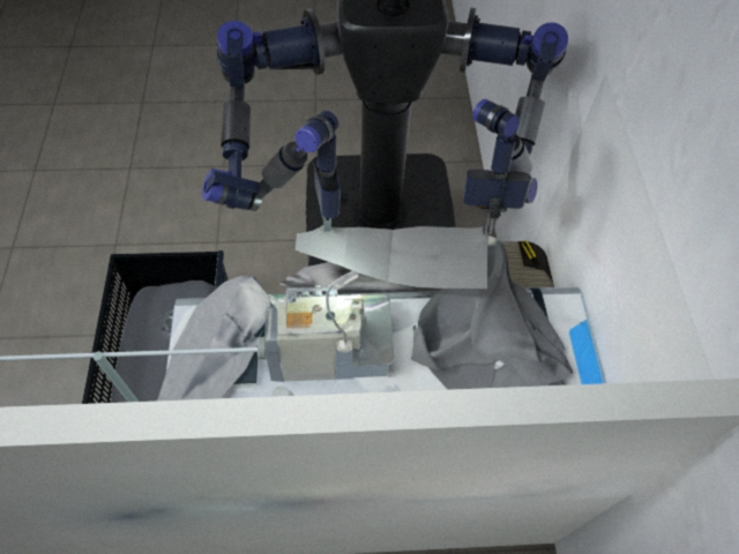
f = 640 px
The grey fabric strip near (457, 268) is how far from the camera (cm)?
178 centimetres
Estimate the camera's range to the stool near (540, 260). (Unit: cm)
221 centimetres
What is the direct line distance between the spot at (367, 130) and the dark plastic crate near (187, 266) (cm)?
79 centimetres
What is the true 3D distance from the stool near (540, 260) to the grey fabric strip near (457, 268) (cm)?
55 centimetres
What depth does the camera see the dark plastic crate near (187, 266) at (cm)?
226 centimetres
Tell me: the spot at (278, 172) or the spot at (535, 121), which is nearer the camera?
The spot at (278, 172)
